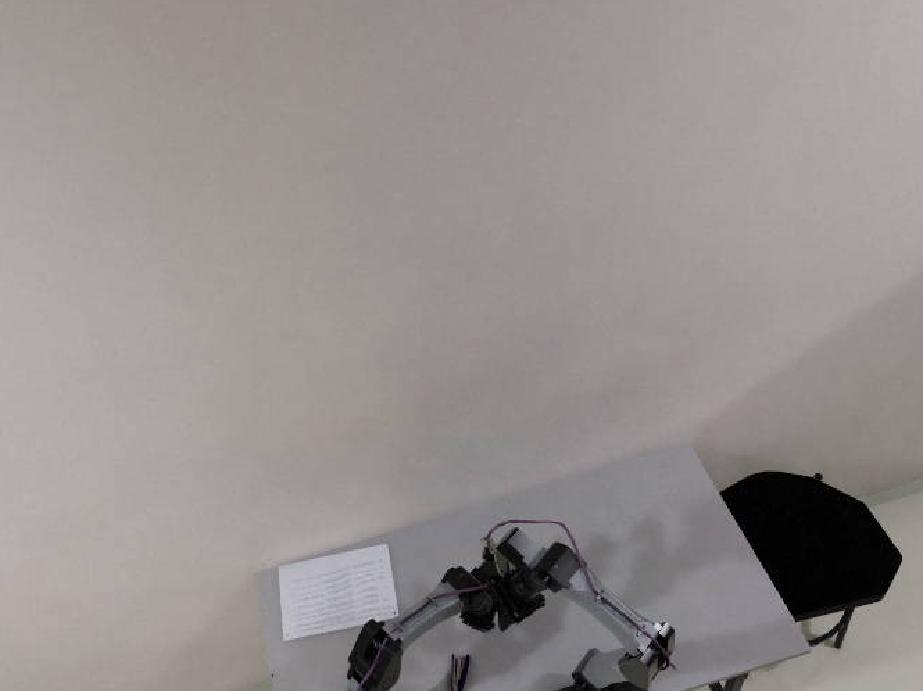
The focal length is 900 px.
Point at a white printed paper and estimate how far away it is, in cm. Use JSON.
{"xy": [331, 598], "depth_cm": 228.5}
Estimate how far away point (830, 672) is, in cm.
270.1
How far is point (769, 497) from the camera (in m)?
2.407
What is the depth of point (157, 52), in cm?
128.6
